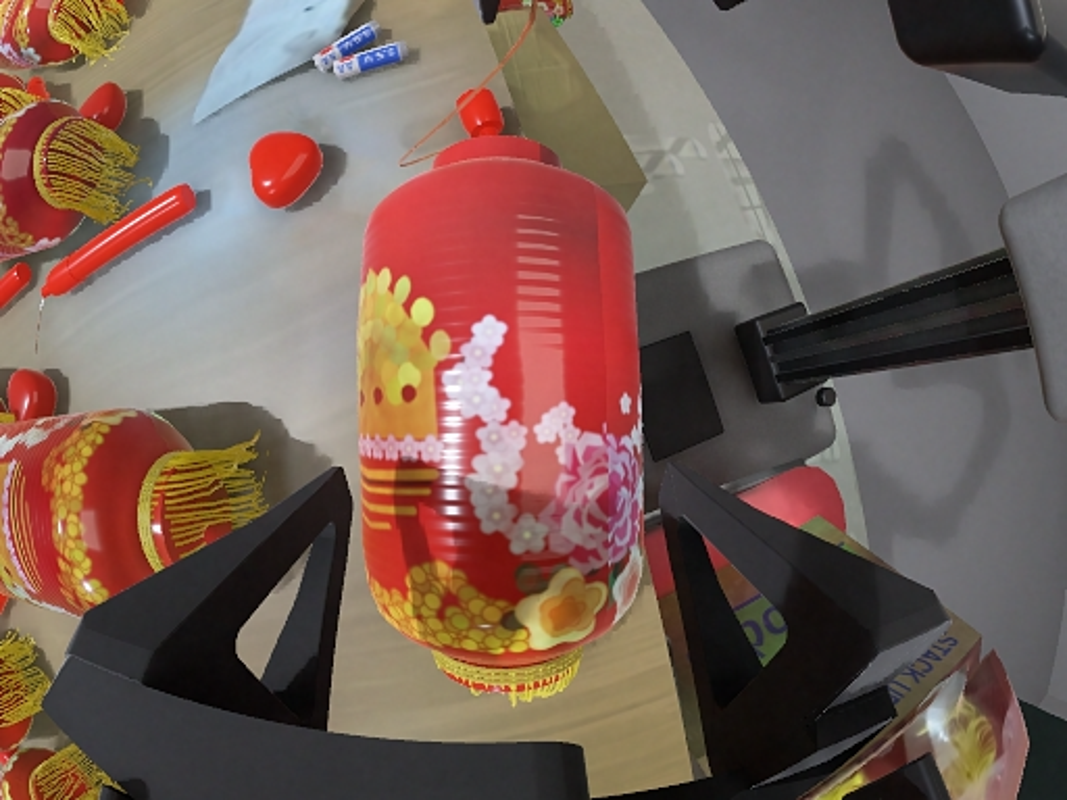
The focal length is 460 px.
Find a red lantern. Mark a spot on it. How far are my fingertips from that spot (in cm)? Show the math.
Where the fingertips would meet: at (506, 485), depth ≈ 11.7 cm
Red lantern: at (482, 271), depth ≈ 12.6 cm
Ahead = object depth - fingertip depth = 12.6 - 11.7 = 0.9 cm
Right of the fingertips ≈ -0.7 cm
Down from the fingertips ≈ -5.8 cm
Distance = √(ahead² + right² + down²) = √(0.9² + (-0.7)² + (-5.8)²) = 5.9 cm
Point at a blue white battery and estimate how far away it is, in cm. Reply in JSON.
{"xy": [332, 53], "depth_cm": 22.0}
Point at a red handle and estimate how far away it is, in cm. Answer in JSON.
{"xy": [84, 263], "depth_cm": 19.5}
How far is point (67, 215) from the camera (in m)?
0.181
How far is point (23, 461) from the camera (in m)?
0.116
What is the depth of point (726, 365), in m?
0.815
